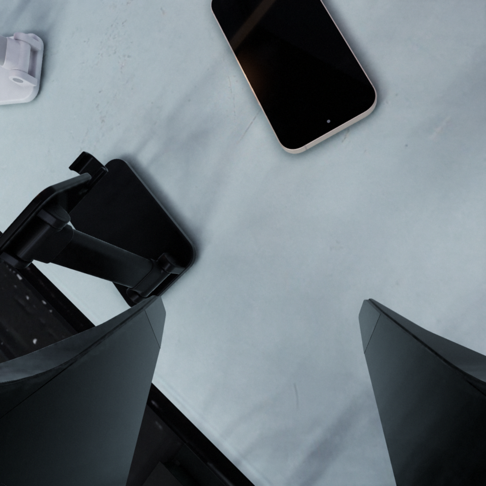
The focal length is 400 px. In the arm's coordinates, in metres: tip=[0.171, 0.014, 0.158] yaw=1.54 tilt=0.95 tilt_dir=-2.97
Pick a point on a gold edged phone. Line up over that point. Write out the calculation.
Gold edged phone: at (303, 35)
Where the gripper would land: (317, 288)
Offset right in the picture ≈ -0.005 m
Offset up in the picture ≈ 0.178 m
Picture right, in the arm's axes = (cos(yaw), sin(yaw)) = (cos(1.54), sin(1.54)) = (0.031, 1.000)
Picture up, in the arm's axes = (-sin(yaw), cos(yaw)) = (-1.000, 0.031)
Move = offset right × picture right + offset up × picture up = -0.005 × (0.031, 1.000) + 0.178 × (-1.000, 0.031) = (-0.178, 0.001) m
Goal = tip + move = (0.171, 0.014) + (-0.178, 0.001) = (-0.007, 0.015) m
Distance to move = √((-0.178)² + 0.001²) = 0.178 m
Already lined up (within 0.02 m)? 0.178 ≥ 0.02, so no
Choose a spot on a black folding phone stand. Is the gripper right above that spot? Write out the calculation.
Black folding phone stand: at (124, 226)
Where the gripper would land: (317, 288)
Offset right in the picture ≈ -0.150 m
Offset up in the picture ≈ 0.046 m
Picture right, in the arm's axes = (cos(yaw), sin(yaw)) = (cos(1.54), sin(1.54)) = (0.031, 1.000)
Picture up, in the arm's axes = (-sin(yaw), cos(yaw)) = (-1.000, 0.031)
Move = offset right × picture right + offset up × picture up = -0.150 × (0.031, 1.000) + 0.046 × (-1.000, 0.031) = (-0.051, -0.149) m
Goal = tip + move = (0.171, 0.014) + (-0.051, -0.149) = (0.120, -0.135) m
Distance to move = √((-0.051)² + (-0.149)²) = 0.157 m
Lined up (within 0.02 m)? 0.157 ≥ 0.02, so no
